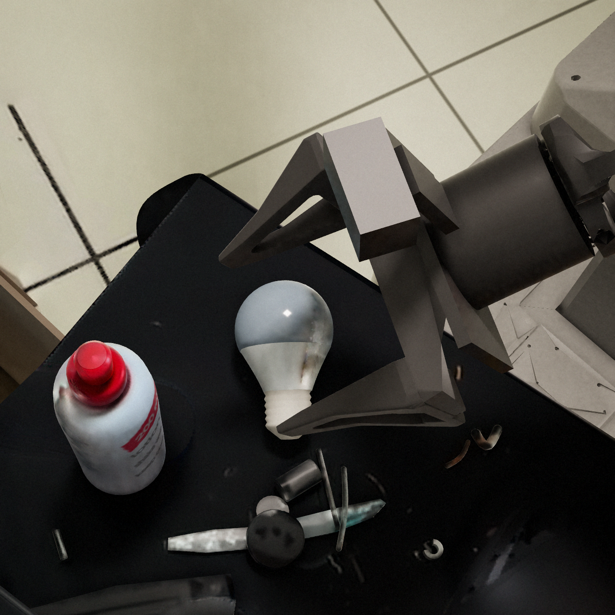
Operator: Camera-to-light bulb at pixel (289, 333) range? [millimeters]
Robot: 590 mm
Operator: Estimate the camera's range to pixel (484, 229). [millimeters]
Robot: 447 mm
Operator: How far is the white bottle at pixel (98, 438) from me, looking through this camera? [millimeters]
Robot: 502 mm
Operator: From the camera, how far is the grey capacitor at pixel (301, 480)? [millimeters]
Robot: 597 mm
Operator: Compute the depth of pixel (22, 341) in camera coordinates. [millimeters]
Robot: 1155 mm
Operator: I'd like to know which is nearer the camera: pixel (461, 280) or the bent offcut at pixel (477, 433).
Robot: pixel (461, 280)
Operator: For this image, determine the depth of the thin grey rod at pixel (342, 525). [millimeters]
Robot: 593 mm
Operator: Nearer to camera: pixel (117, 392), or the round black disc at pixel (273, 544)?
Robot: pixel (117, 392)
